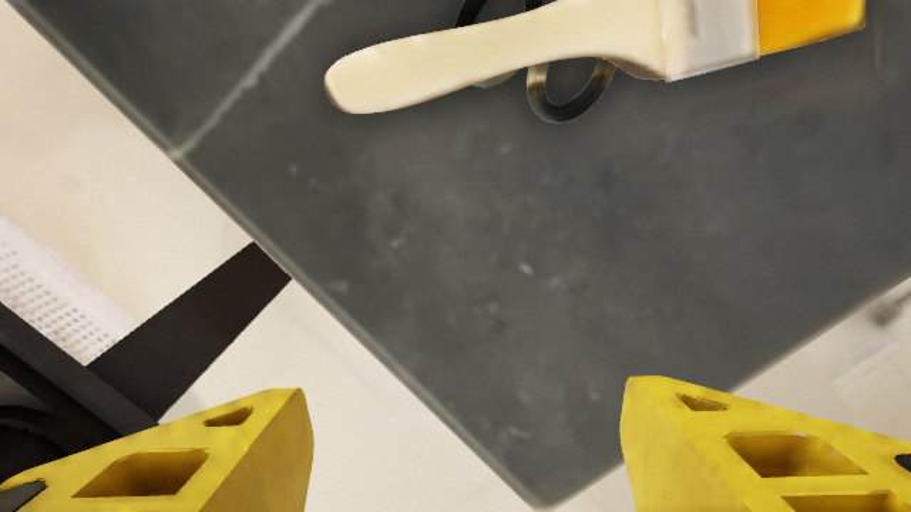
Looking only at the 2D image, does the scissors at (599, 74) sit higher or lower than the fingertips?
Higher.
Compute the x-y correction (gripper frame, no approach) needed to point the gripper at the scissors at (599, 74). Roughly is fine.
5 cm to the right / 2 cm up.
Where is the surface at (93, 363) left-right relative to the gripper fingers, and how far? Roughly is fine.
17 cm to the left.
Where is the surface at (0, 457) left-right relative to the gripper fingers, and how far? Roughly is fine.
17 cm to the left.
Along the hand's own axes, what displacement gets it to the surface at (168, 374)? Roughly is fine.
15 cm to the left / 15 cm down / 17 cm forward.
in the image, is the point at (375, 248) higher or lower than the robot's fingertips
Higher.
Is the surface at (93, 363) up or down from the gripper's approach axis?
Down.
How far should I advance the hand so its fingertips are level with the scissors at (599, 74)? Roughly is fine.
13 cm.
